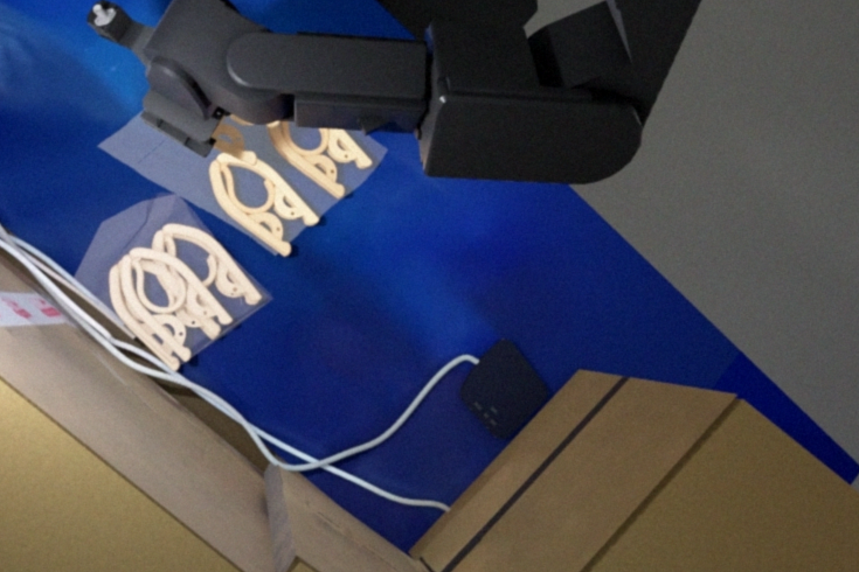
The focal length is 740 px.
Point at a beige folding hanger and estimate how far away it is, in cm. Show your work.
Position in the image: (271, 176)
Edge pixels: (238, 219), (280, 177)
Span in pixels = √((280 − 238)² + (219 − 177)²) = 59 px
Real span ≈ 6.7 cm
Distance from the camera = focal length × real span / span in pixels = 740 × 6.7 / 59 = 84.0 cm
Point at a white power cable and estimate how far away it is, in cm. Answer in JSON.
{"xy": [198, 388], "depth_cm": 81.5}
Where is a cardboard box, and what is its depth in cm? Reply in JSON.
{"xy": [605, 537], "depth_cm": 60.2}
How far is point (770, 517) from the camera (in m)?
0.624
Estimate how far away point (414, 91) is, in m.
0.558
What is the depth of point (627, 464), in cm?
66.4
